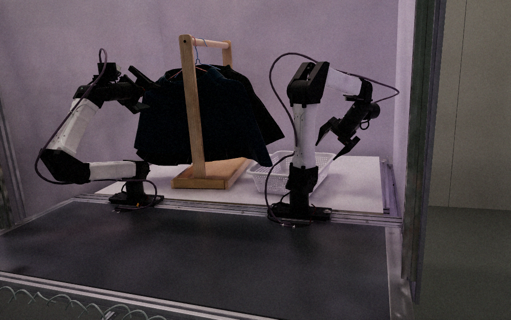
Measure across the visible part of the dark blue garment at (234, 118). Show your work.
Physical size: about 21.6 cm
Edge pixels: (201, 131), (253, 112)
Size in the image = sqrt((253 - 201)^2 + (131 - 112)^2) = 55 px
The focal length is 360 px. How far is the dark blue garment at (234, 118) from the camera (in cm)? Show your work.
Distance = focal length * physical size / size in the image = 360 * 21.6 / 55 = 141.4 cm
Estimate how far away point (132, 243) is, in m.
1.01
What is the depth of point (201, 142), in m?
1.39
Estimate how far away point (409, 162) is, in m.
0.72
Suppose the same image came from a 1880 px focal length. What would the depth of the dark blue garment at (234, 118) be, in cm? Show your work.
Distance = focal length * physical size / size in the image = 1880 * 21.6 / 55 = 738.3 cm
